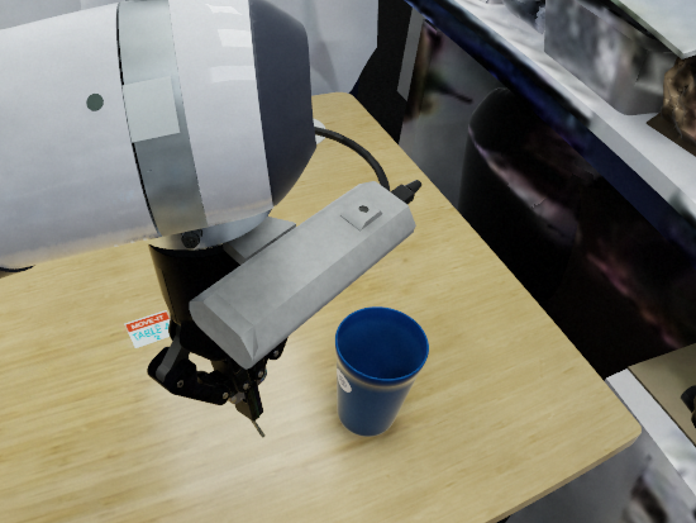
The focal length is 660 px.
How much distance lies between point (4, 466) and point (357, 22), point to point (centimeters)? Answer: Around 120.6 cm.
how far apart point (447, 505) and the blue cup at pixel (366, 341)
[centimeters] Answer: Around 18.0 cm.
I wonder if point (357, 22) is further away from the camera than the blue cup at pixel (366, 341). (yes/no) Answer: Yes.
